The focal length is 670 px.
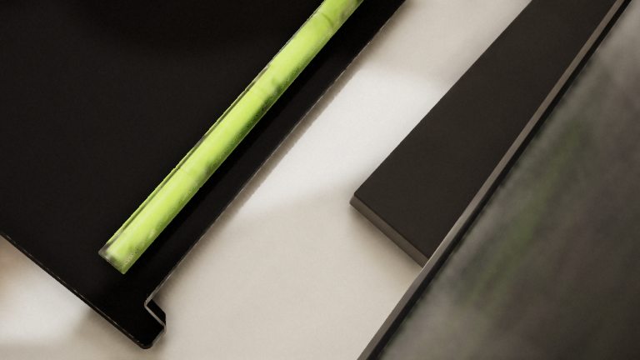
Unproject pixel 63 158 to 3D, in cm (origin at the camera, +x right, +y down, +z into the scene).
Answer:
(-15.4, -1.3, 40.0)

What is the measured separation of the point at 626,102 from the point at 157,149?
0.282 m

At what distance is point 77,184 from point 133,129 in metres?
0.047

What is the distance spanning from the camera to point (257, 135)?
1.367ft

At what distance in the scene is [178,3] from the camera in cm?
43.7

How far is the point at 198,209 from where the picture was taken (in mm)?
399

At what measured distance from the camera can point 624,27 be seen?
274 millimetres

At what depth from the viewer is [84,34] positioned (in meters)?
0.424

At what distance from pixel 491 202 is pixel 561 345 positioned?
0.135 m

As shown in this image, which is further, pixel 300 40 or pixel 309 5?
pixel 309 5

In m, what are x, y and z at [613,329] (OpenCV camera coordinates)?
(0.051, 0.026, 0.116)

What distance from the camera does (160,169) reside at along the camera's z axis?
404 mm

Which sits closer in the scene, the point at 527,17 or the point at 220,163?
the point at 220,163

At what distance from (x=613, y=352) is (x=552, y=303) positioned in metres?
0.035

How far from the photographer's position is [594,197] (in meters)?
0.168

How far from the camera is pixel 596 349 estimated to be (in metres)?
0.116

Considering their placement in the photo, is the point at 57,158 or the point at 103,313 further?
the point at 57,158
